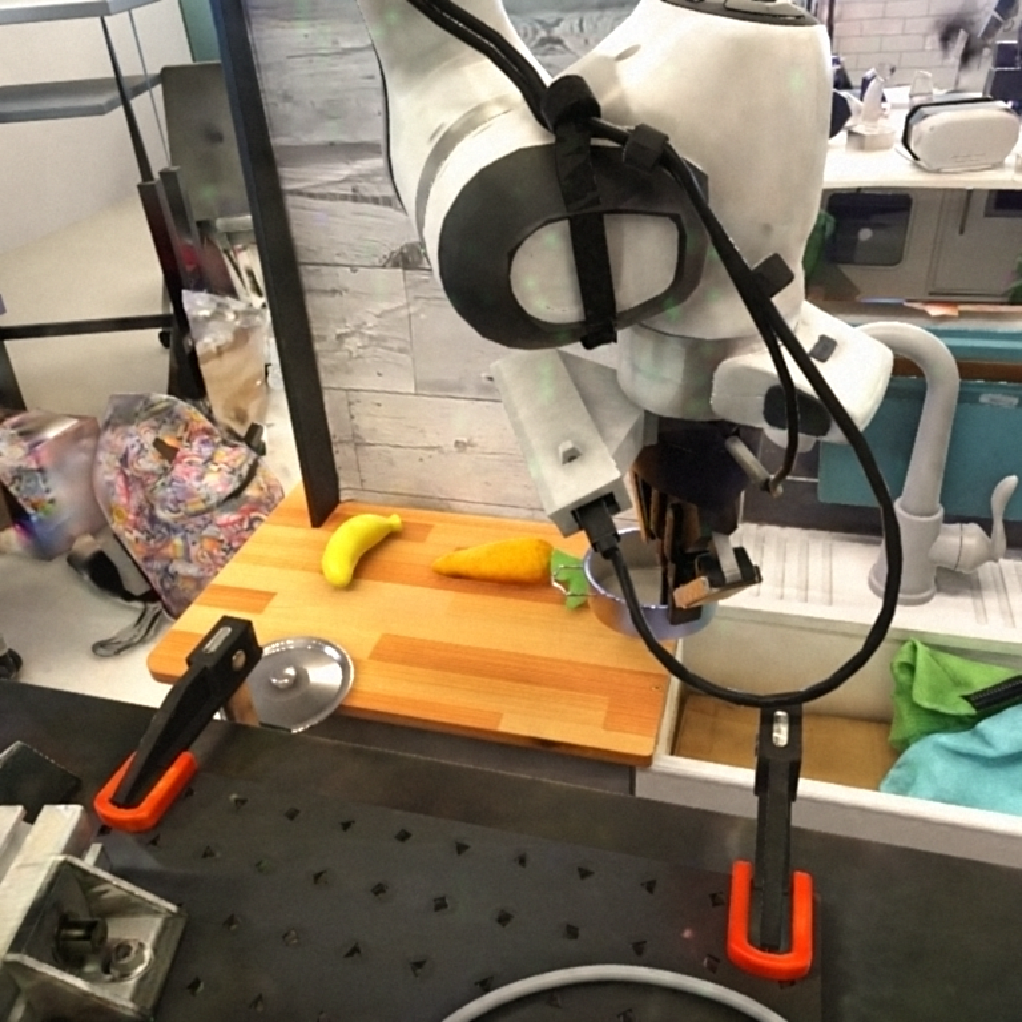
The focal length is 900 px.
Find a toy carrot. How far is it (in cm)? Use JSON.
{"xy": [502, 567], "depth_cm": 72.9}
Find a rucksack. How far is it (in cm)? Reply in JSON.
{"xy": [178, 463], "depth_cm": 175.4}
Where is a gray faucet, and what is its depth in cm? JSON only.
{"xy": [933, 355], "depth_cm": 59.2}
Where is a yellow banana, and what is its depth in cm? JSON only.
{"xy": [345, 536], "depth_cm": 76.7}
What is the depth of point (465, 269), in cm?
35.2
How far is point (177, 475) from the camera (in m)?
1.736
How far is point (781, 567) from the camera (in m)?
0.742
